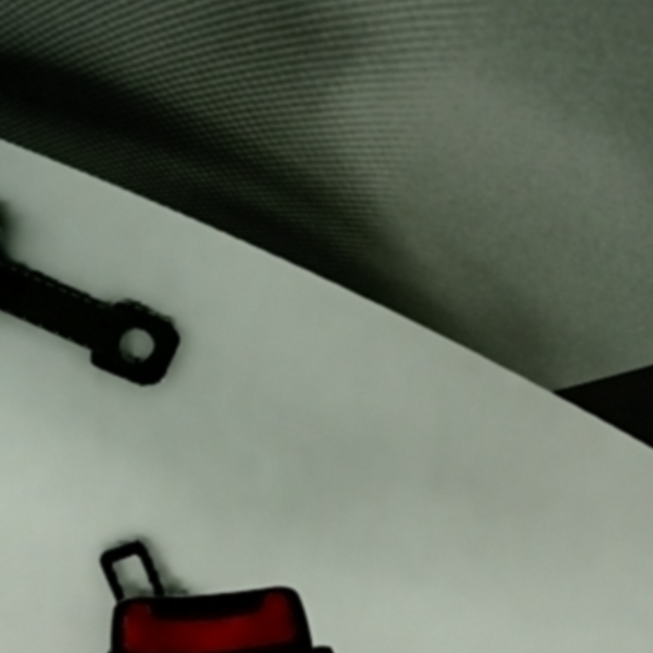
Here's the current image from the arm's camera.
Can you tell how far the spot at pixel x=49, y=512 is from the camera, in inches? 9.6 in
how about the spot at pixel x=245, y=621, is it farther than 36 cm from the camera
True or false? false
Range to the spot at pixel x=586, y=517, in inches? 12.3 in
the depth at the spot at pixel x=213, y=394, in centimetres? 25.8 cm
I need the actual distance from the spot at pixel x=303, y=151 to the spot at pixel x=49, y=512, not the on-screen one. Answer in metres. 0.191 m
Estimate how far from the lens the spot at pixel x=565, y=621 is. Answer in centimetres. 31.8 cm
